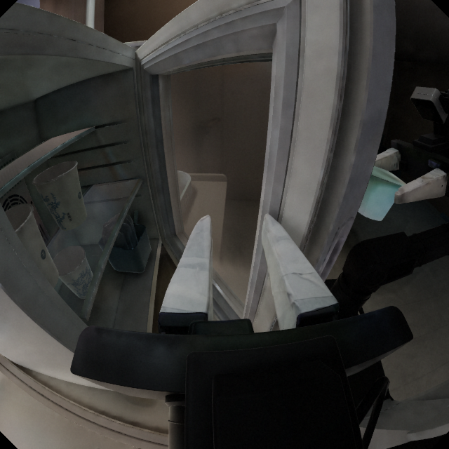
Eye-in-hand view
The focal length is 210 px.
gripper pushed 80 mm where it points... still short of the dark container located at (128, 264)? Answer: yes
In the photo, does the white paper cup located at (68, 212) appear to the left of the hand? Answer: yes
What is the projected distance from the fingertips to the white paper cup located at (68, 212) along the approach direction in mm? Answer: Approximately 109 mm.
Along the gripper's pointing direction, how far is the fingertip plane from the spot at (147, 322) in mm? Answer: 53 mm.
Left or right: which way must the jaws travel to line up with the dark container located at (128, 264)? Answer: Pretty sure it's left.
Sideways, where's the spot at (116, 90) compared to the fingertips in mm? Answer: About 179 mm to the left, I think.
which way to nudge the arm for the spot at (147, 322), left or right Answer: Left!
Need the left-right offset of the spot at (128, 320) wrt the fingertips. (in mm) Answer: 169 mm to the left, more or less.
